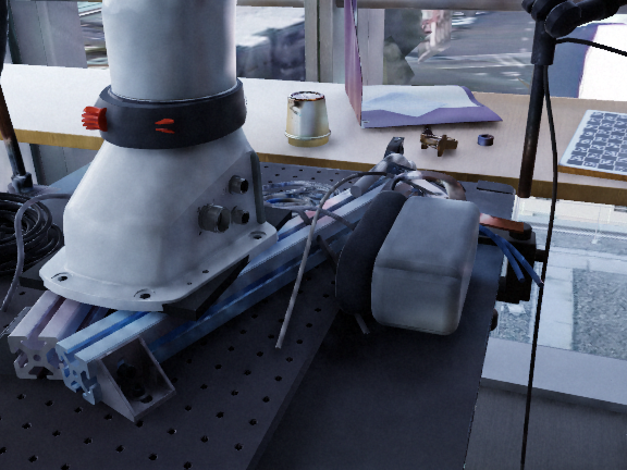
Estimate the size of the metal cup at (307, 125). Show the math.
Actual span ≈ 9.2 cm
Opposite edges: (307, 91), (307, 147)
Span in the image = 147 - 91 = 56 px
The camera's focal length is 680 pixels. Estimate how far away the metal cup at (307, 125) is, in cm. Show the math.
Distance from the camera = focal length × actual span / span in the image = 680 × 9.2 / 56 = 111.7 cm
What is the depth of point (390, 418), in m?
0.500
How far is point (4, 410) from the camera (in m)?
0.499
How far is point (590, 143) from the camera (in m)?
1.018
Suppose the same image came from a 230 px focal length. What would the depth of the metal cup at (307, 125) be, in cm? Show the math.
Distance from the camera = focal length × actual span / span in the image = 230 × 9.2 / 56 = 37.8 cm
